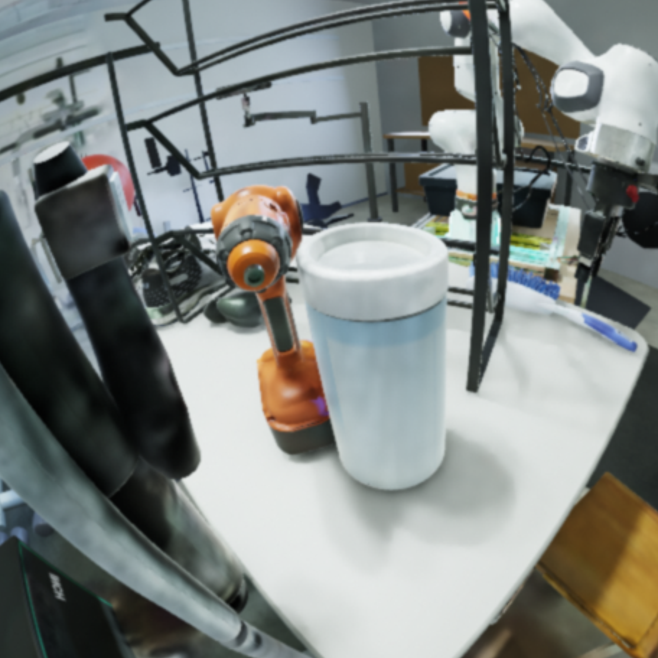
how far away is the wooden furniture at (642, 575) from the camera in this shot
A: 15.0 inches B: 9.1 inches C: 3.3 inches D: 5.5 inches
A

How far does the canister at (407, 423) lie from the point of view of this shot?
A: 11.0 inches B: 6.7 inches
A

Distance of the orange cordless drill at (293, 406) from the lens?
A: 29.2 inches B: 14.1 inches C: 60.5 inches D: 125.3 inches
B

